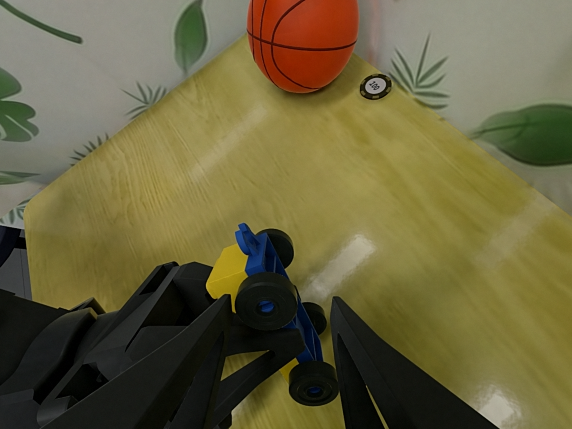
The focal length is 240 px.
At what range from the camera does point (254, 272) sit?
0.349ft

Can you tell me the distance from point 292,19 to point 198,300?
0.263 m

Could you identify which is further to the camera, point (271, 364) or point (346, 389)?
point (271, 364)

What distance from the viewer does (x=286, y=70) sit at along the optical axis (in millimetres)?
263

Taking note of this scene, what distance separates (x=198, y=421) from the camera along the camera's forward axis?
77mm

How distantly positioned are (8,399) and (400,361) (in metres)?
0.172

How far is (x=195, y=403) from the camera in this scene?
0.080m

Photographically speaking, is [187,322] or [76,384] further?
[187,322]

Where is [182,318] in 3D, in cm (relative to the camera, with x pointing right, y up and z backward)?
(-8.0, -8.1, -18.3)

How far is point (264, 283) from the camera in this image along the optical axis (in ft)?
0.318

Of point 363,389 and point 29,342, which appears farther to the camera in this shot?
point 29,342

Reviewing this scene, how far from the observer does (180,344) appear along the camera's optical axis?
2.60 inches

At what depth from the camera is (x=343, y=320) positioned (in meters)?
0.085

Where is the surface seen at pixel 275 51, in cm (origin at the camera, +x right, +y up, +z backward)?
(-1.1, 17.3, -24.9)

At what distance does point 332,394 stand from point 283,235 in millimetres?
89

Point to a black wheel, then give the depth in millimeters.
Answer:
[247, 310], 103 millimeters

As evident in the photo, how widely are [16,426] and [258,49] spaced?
338mm

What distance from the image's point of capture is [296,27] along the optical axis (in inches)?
9.04
